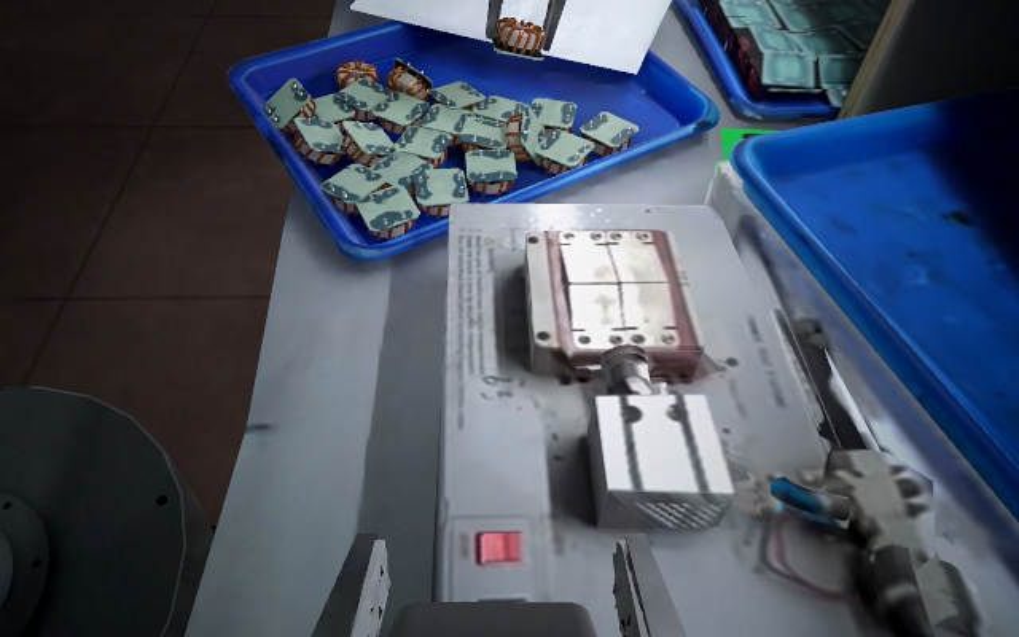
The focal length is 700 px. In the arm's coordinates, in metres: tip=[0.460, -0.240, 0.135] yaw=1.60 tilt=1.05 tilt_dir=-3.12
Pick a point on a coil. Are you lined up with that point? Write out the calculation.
Coil: pixel (508, 40)
Going straight down, the gripper lands: below the picture
Offset right in the picture ≈ 0.002 m
Offset up in the picture ≈ 0.404 m
Picture right, in the arm's axes = (cos(yaw), sin(yaw)) = (cos(1.60), sin(1.60)) = (-0.029, 1.000)
Picture up, in the arm's axes = (-sin(yaw), cos(yaw)) = (-1.000, -0.029)
Move = offset right × picture right + offset up × picture up = 0.002 × (-0.029, 1.000) + 0.404 × (-1.000, -0.029) = (-0.404, -0.010) m
Target = tip + move = (0.460, -0.240) + (-0.404, -0.010) = (0.056, -0.250) m
Length of the move = √((-0.404)² + (-0.010)²) = 0.404 m
Lined up (within 0.02 m)? 0.404 ≥ 0.02, so no
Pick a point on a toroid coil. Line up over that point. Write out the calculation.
Toroid coil: pixel (365, 183)
Going straight down, the gripper lands: below the picture
Offset right in the picture ≈ -0.095 m
Offset up in the picture ≈ 0.327 m
Picture right, in the arm's axes = (cos(yaw), sin(yaw)) = (cos(1.60), sin(1.60)) = (-0.029, 1.000)
Picture up, in the arm's axes = (-sin(yaw), cos(yaw)) = (-1.000, -0.029)
Move = offset right × picture right + offset up × picture up = -0.095 × (-0.029, 1.000) + 0.327 × (-1.000, -0.029) = (-0.324, -0.104) m
Target = tip + move = (0.460, -0.240) + (-0.324, -0.104) = (0.136, -0.344) m
Length of the move = √((-0.324)² + (-0.104)²) = 0.340 m
Lined up to begin with (within 0.02 m)? 0.340 ≥ 0.02, so no
